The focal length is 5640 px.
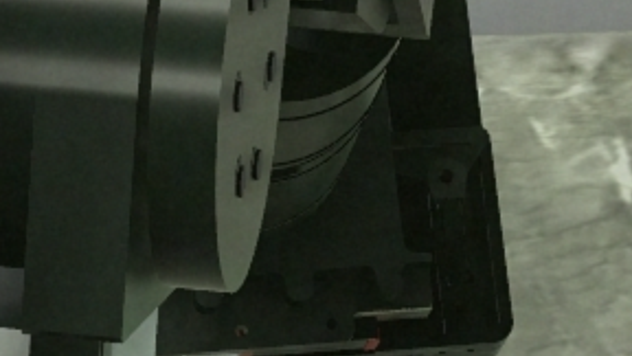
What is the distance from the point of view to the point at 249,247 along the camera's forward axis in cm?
85.2

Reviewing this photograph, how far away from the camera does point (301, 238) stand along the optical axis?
123.3 centimetres

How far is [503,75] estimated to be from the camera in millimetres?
1571

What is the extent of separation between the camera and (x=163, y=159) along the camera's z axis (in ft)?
2.665

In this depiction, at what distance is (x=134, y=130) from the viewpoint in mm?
812

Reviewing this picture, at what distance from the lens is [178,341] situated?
122.8 centimetres

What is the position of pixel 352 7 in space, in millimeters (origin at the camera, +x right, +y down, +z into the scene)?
(7, -32, 1051)

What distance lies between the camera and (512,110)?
1.555 m

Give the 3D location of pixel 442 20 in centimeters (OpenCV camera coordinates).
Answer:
(2.9, -3.5, 127.6)

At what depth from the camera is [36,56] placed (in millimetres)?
813

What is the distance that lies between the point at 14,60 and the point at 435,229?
448mm

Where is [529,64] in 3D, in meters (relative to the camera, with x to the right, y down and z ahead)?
(0.060, -0.032, 1.576)

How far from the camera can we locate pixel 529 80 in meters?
1.569
